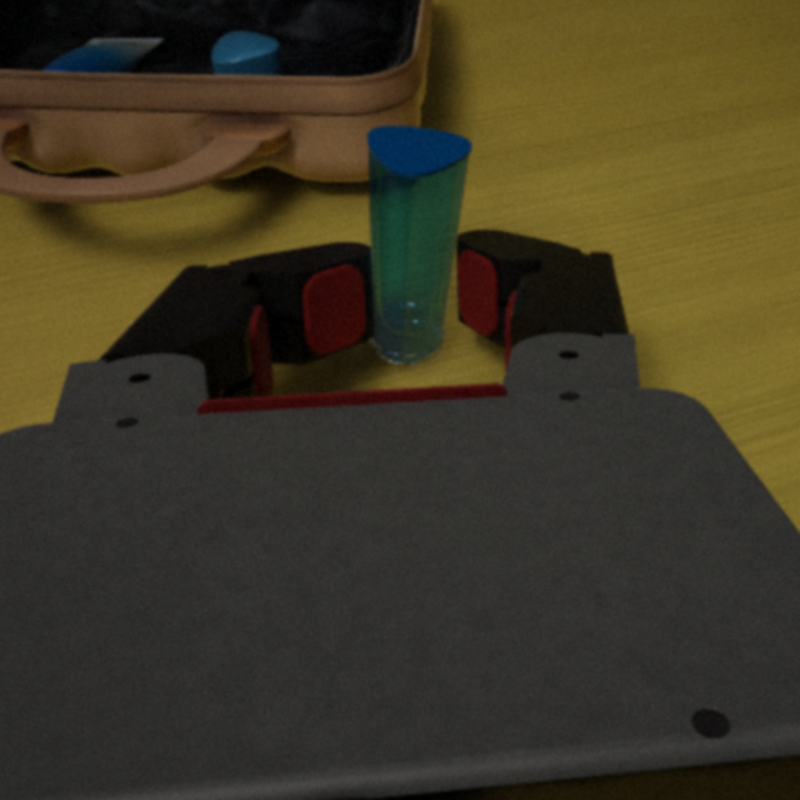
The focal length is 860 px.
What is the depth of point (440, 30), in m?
0.639
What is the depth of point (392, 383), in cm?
39.4
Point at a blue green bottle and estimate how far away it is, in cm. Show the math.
Position in the image: (421, 193)
Edge pixels: (370, 245), (455, 245)
Span in the image = 455 - 370 = 85 px
Actual span ≈ 3.6 cm
Depth = focal length · actual span / span in the image = 860 · 3.6 / 85 = 36.4 cm
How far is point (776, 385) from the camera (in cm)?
40.2
